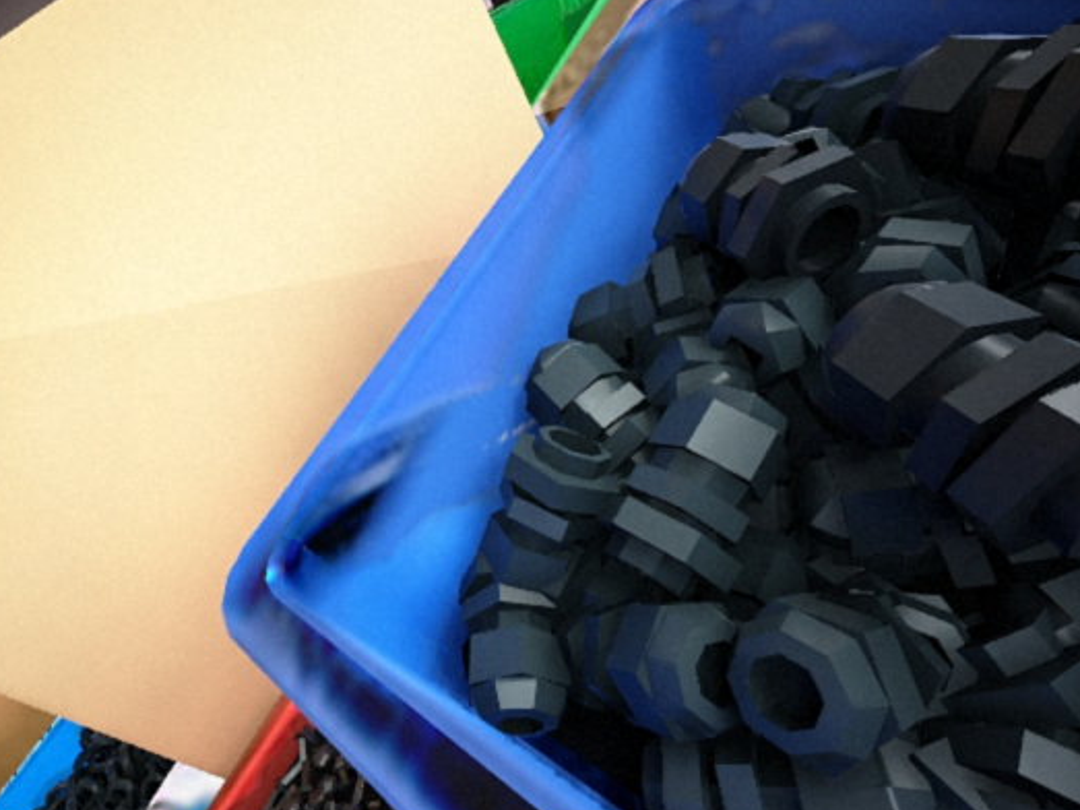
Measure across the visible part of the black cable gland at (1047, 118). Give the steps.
True size ≈ 2.7 cm
Edge pixels: (1038, 35), (1057, 208)
Size in pixels = √((1057 − 1038)² + (208 − 35)²) = 174 px
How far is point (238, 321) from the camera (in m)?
0.174
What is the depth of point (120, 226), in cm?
14.8
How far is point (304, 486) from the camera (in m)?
0.088
